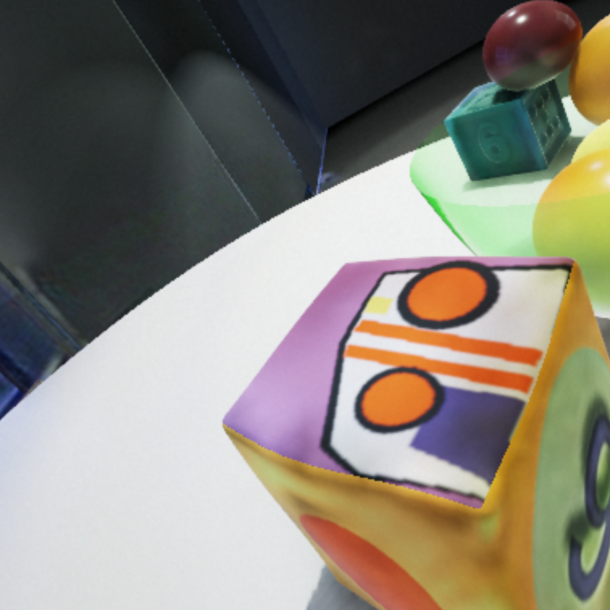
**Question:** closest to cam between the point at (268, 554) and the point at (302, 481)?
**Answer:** The point at (302, 481).

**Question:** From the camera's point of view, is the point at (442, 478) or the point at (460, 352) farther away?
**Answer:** The point at (460, 352).

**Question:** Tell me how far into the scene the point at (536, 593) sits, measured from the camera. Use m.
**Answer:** About 0.094 m.

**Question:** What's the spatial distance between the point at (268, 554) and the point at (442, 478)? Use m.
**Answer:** About 0.133 m.

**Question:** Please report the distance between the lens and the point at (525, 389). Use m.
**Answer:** About 0.094 m.

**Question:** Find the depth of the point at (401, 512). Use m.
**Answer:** About 0.090 m.

